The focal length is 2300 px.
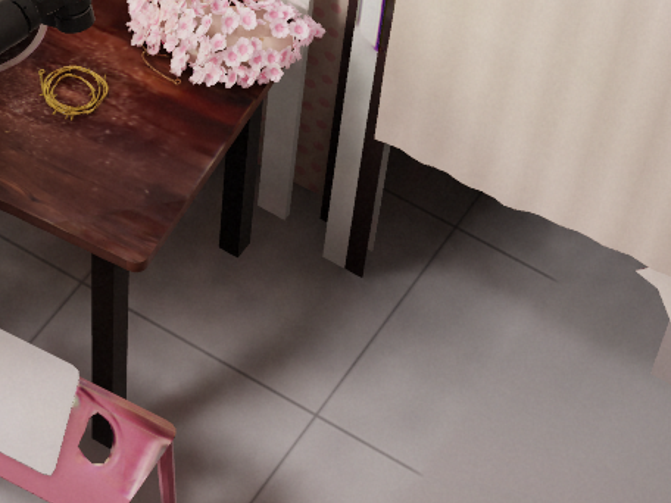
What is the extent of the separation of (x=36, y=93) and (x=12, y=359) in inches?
20.29

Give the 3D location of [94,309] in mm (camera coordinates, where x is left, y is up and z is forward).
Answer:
(458, -111, 4388)

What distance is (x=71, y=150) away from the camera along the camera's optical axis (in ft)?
14.037

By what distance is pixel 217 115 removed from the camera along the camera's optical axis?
4.357 meters

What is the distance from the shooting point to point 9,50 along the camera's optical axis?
14.455ft

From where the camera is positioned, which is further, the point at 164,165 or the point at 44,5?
the point at 164,165

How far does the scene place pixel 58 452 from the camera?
4318 millimetres

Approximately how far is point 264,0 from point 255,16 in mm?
143

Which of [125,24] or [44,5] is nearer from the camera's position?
[44,5]

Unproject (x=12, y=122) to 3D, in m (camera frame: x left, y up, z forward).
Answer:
(0.604, 0.241, 4.305)

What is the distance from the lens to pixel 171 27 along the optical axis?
4.338m

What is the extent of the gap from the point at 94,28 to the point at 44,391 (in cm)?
70.8

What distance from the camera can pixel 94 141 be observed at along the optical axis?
4.295 meters

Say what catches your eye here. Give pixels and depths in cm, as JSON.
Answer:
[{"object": "small yellow wire coil", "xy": [58, 109], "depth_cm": 432.0}]

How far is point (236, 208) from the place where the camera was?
4940 mm

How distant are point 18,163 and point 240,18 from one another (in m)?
0.507

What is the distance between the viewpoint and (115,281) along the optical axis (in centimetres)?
428.2
